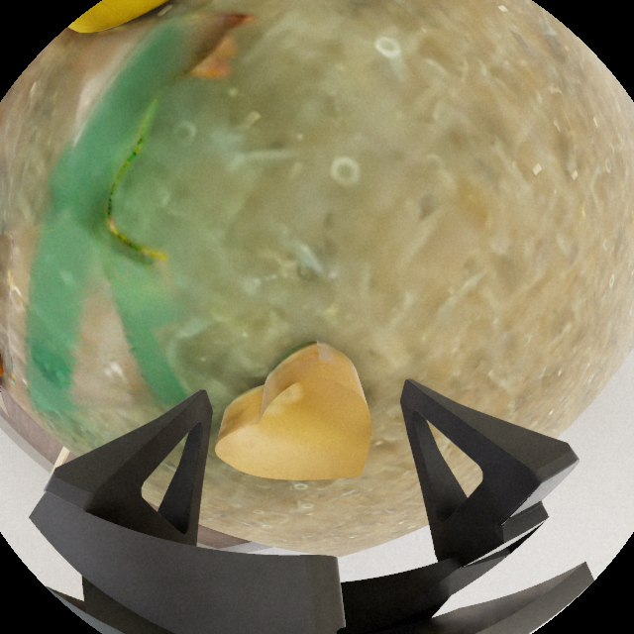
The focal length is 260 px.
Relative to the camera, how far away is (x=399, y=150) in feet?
0.272

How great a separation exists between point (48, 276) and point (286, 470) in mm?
166

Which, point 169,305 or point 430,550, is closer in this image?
point 169,305

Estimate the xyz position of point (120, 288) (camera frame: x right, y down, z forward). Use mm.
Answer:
(-90, -13, 97)

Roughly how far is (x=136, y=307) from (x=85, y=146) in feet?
0.267

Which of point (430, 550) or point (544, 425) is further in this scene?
point (430, 550)

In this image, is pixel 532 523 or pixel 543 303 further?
pixel 543 303

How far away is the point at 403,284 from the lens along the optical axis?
10.8 centimetres

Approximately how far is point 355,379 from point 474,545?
0.079 m

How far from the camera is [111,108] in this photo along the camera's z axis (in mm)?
61

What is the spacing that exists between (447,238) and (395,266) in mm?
27

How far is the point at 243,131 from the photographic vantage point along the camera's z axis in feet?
0.250

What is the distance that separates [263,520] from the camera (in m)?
0.205

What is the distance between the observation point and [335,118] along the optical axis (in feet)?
0.252

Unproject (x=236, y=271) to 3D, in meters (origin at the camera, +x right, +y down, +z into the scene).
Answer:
(-0.032, -0.018, 0.100)

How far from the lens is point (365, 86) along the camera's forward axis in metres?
0.071

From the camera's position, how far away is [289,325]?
0.367 feet
